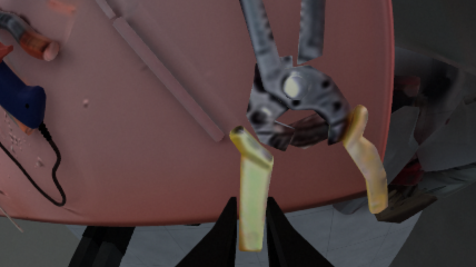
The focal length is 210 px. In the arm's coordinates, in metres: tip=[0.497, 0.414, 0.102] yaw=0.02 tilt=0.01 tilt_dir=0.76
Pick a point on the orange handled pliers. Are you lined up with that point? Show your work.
Orange handled pliers: at (30, 43)
Where the gripper would land: (250, 172)
Offset right in the picture ≈ -0.142 m
Offset up in the picture ≈ 0.111 m
Picture right, in the arm's axes = (cos(yaw), sin(yaw)) = (cos(0.02), sin(0.02)) = (1.000, 0.020)
Picture up, in the arm's axes = (-sin(yaw), cos(yaw)) = (-0.020, 1.000)
Move = offset right × picture right + offset up × picture up = -0.142 × (1.000, 0.020) + 0.111 × (-0.020, 1.000) = (-0.144, 0.108) m
Goal = tip + move = (0.497, 0.414) + (-0.144, 0.108) = (0.353, 0.522) m
Length of the move = √((-0.144)² + 0.108²) = 0.180 m
Lined up (within 0.02 m)? 0.180 ≥ 0.02, so no
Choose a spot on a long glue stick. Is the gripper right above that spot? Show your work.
Long glue stick: at (127, 35)
Where the gripper would land: (250, 172)
Offset right in the picture ≈ -0.064 m
Offset up in the picture ≈ 0.095 m
Picture right, in the arm's axes = (cos(yaw), sin(yaw)) = (cos(0.02), sin(0.02)) = (1.000, 0.020)
Picture up, in the arm's axes = (-sin(yaw), cos(yaw)) = (-0.020, 1.000)
Move = offset right × picture right + offset up × picture up = -0.064 × (1.000, 0.020) + 0.095 × (-0.020, 1.000) = (-0.066, 0.094) m
Goal = tip + move = (0.497, 0.414) + (-0.066, 0.094) = (0.431, 0.508) m
Length of the move = √((-0.066)² + 0.094²) = 0.115 m
Lined up (within 0.02 m)? 0.115 ≥ 0.02, so no
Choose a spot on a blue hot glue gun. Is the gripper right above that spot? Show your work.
Blue hot glue gun: at (25, 97)
Where the gripper would land: (250, 172)
Offset right in the picture ≈ -0.160 m
Offset up in the picture ≈ 0.076 m
Picture right, in the arm's axes = (cos(yaw), sin(yaw)) = (cos(0.02), sin(0.02)) = (1.000, 0.020)
Picture up, in the arm's axes = (-sin(yaw), cos(yaw)) = (-0.020, 1.000)
Move = offset right × picture right + offset up × picture up = -0.160 × (1.000, 0.020) + 0.076 × (-0.020, 1.000) = (-0.162, 0.073) m
Goal = tip + move = (0.497, 0.414) + (-0.162, 0.073) = (0.335, 0.487) m
Length of the move = √((-0.162)² + 0.073²) = 0.178 m
Lined up (within 0.02 m)? 0.178 ≥ 0.02, so no
